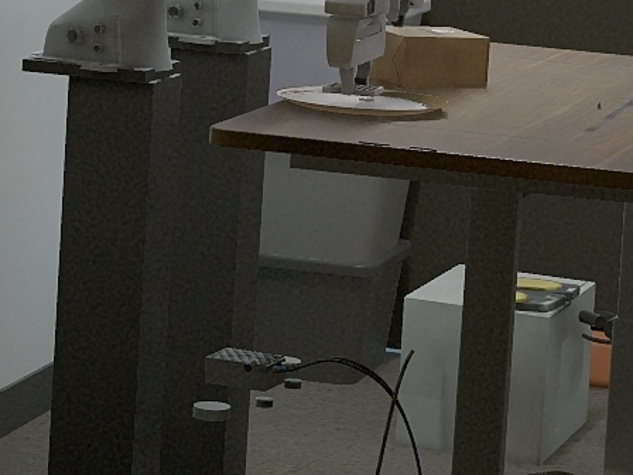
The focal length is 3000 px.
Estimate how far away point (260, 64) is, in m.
5.222
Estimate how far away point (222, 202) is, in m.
5.186
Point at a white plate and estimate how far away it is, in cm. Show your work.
Location: (410, 105)
Edge pixels: (277, 95), (444, 106)
Size in the image = sqrt((444 - 277)**2 + (106 - 95)**2) = 167 px
Physical size ~ 25.9 cm
Distance = focal length * physical size / size in the image = 3000 * 25.9 / 167 = 465.3 cm
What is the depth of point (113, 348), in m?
4.727
